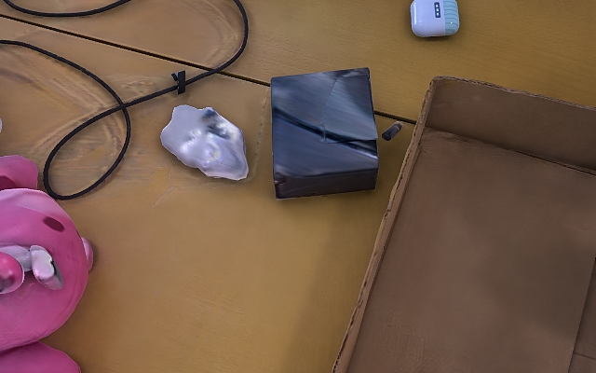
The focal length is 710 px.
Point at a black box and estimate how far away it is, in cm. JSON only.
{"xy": [315, 111], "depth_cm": 63.6}
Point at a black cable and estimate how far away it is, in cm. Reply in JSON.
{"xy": [181, 81], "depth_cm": 69.2}
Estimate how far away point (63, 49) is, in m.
0.741
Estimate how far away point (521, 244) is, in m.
0.617
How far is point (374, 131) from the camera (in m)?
0.620
